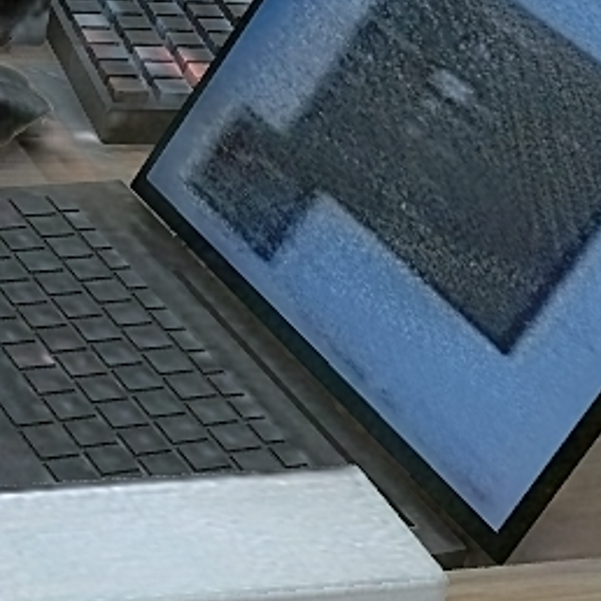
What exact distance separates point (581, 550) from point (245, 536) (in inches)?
9.60

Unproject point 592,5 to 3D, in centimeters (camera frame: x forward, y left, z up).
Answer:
(100.7, -10.9, 11.0)

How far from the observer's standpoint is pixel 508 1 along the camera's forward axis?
104.1 cm

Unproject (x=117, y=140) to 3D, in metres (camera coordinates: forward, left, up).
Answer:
(1.250, 0.084, 0.073)

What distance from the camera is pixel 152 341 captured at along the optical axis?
3.451 feet

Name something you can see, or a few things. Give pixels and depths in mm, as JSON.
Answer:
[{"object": "white power socket box", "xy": [36, 569], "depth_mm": 744}, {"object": "black laptop", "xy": [401, 175], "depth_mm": 1049}]

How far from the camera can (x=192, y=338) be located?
1.06 m

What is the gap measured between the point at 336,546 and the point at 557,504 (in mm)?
252

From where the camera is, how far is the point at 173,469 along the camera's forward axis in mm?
966

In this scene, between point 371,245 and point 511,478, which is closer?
point 511,478

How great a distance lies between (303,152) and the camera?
1.10 meters

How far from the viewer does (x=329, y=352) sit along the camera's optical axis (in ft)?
3.41

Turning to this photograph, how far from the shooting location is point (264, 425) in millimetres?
1006

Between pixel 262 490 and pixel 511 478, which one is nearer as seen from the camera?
pixel 262 490

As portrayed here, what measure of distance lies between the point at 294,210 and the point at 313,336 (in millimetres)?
62

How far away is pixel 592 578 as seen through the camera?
2.901 ft

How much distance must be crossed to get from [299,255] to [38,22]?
314mm
